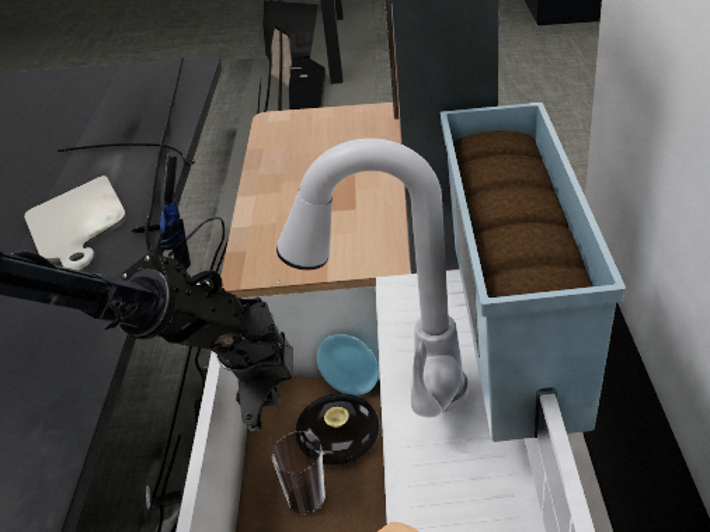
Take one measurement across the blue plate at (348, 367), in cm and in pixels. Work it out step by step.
Physical span ≈ 7.3 cm
Edge pixels: (324, 341), (371, 388)
Apparent span = √((371 − 324)² + (388 − 341)²) = 66 px
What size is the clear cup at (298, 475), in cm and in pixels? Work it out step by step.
Physical span ≈ 7.7 cm
Edge pixels: (295, 432), (301, 513)
Apparent span = √((301 − 295)² + (513 − 432)²) = 81 px
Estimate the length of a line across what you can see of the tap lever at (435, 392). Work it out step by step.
Physical span ≈ 5.2 cm
Edge pixels: (434, 418), (437, 355)
Apparent span = √((437 − 434)² + (418 − 355)²) = 63 px
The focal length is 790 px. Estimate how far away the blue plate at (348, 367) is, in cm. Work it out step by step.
Distance from the camera = focal length × physical span ÷ apparent span = 790 × 7.3 ÷ 66 = 87.4 cm
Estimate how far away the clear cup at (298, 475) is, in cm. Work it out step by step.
Distance from the camera = focal length × physical span ÷ apparent span = 790 × 7.7 ÷ 81 = 75.1 cm
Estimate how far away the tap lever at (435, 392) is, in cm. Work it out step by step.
Distance from the camera = focal length × physical span ÷ apparent span = 790 × 5.2 ÷ 63 = 65.2 cm
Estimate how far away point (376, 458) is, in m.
0.79
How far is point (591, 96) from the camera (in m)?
2.42
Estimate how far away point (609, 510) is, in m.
1.19
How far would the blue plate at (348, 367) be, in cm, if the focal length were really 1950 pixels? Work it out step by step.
Distance from the camera = focal length × physical span ÷ apparent span = 1950 × 7.3 ÷ 66 = 215.7 cm
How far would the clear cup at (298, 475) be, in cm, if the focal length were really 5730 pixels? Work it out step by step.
Distance from the camera = focal length × physical span ÷ apparent span = 5730 × 7.7 ÷ 81 = 544.7 cm
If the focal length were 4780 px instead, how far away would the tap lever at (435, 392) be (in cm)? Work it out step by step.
Distance from the camera = focal length × physical span ÷ apparent span = 4780 × 5.2 ÷ 63 = 394.5 cm
